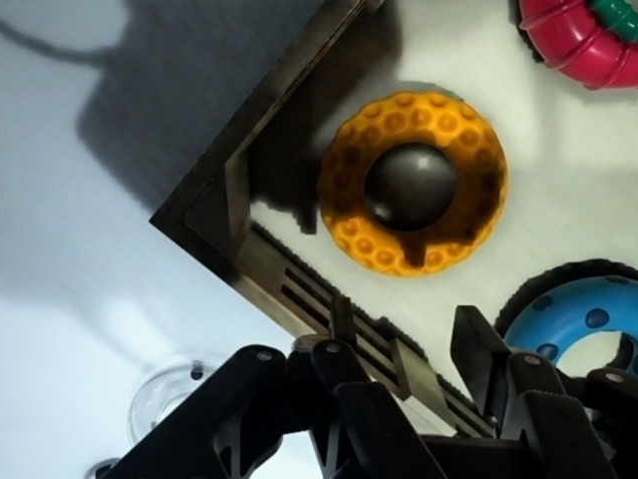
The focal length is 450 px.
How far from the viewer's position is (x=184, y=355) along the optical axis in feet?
0.857

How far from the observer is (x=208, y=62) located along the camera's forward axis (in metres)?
0.211

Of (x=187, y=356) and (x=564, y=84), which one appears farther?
(x=187, y=356)

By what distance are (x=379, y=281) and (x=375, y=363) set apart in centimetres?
4.4

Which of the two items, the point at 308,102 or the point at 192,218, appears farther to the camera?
the point at 308,102

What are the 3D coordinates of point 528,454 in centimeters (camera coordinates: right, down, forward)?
(4.2, 4.3, 9.2)

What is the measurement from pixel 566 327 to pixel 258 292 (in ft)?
0.487

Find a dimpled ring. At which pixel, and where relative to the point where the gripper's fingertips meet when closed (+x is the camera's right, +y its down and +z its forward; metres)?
(427,115), offset (0.016, -0.084, 0.024)

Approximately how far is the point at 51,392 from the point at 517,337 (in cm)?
27.2

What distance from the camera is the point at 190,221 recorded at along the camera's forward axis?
0.591 feet

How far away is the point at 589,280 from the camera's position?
0.225 metres

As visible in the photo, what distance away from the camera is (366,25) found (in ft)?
0.667

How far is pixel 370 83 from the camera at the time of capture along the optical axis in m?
0.211

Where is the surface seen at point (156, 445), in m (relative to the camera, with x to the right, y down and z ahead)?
(-0.031, 0.039, 0.084)

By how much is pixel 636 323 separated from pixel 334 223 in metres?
0.151

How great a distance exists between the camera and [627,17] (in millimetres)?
168

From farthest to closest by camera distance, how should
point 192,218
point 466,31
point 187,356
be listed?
point 187,356, point 466,31, point 192,218

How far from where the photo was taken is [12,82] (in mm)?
215
